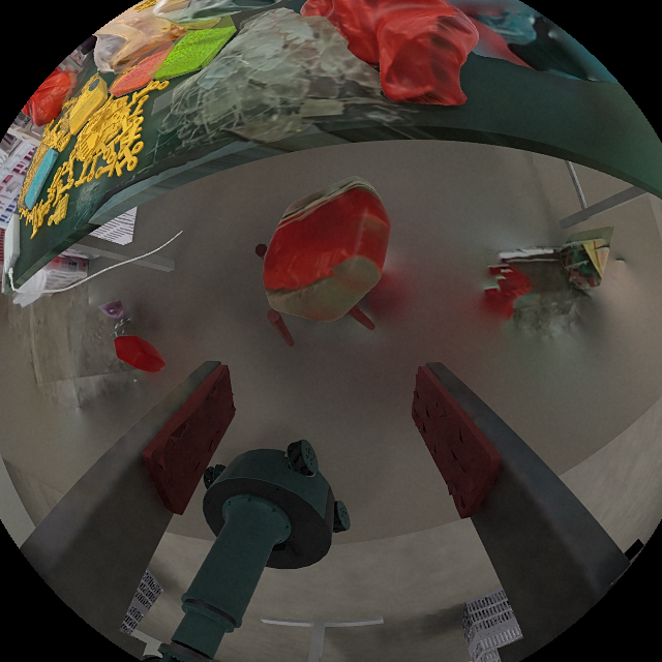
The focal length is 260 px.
(1) Tell me the distance from the viewpoint to the red stool near column 341, row 261.
Solution: 33.6 centimetres
(2) Which is closer to where the photo was taken from, the spot at column 345, row 592 or the spot at column 221, row 134?
Solution: the spot at column 221, row 134
(3) What's the depth to the spot at column 300, row 129?
Solution: 20.7 centimetres
(4) How far off is the red stool near column 341, row 261 from the spot at column 221, row 134?
Solution: 21.9 centimetres
(5) Tell me how far into the scene the spot at column 393, row 583 sits, measured from the camera.
Solution: 98.6 centimetres
(6) Checking: how far is the spot at column 456, row 570 from my camera right now?
Solution: 95.7 centimetres
(7) what depth is the spot at column 282, row 595 at
Solution: 104.3 centimetres
